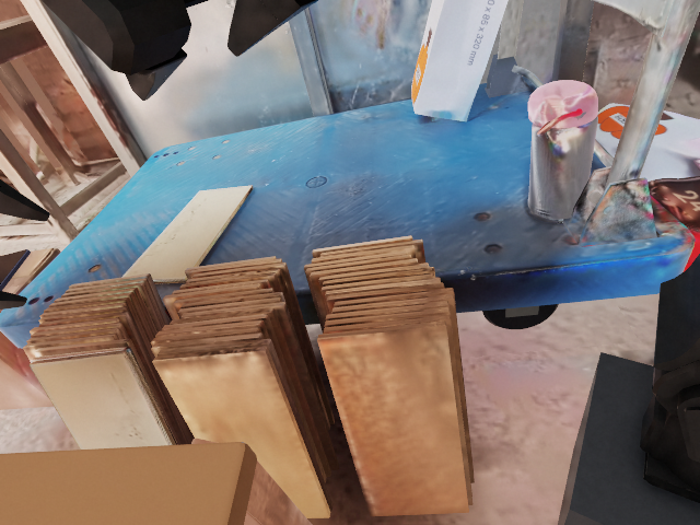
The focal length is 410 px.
In this photo, of the tan wooden strip near 357,245 and the spot at 201,348, the one closer to the camera is the spot at 201,348.
Of the spot at 598,369 and the white paper packaging near 463,49, the camera is farther from the white paper packaging near 463,49.
The spot at 681,462 appears at a camera distance of 262 millimeters.
Along the camera's viewing axis, the spot at 573,508 is 278 millimeters out.
The camera's distance to the spot at 149,396 comes out to 434 millimeters.
The camera sees the spot at 424,478 at a depth of 426 millimeters.
